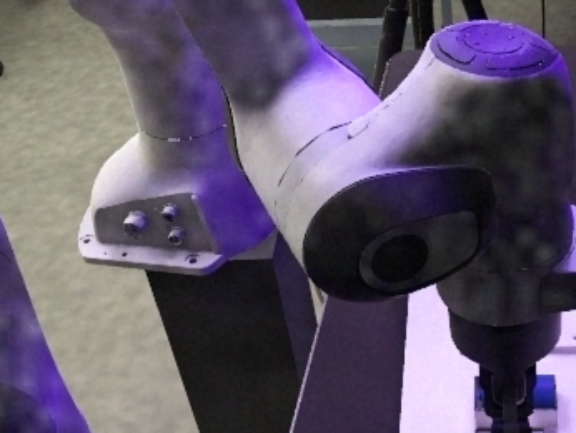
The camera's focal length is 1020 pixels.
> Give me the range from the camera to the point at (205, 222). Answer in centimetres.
103.0 cm
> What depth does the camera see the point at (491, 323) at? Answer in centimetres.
63.2 cm
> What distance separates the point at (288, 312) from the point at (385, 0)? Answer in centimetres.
111.5 cm
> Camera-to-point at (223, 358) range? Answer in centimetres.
116.2 cm
